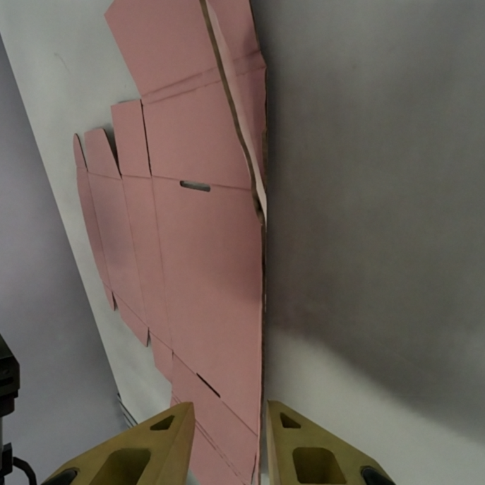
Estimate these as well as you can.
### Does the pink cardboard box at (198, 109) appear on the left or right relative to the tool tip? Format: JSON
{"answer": "left"}

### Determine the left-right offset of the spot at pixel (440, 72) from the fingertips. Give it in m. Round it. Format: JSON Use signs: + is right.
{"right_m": 0.05}

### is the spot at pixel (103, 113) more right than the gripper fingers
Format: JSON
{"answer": false}

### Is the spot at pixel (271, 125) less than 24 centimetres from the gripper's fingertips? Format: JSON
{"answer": true}

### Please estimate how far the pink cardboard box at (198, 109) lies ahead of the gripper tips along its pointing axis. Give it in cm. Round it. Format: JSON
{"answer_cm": 6}

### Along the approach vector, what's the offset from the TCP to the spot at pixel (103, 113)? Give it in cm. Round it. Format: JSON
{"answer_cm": 15}

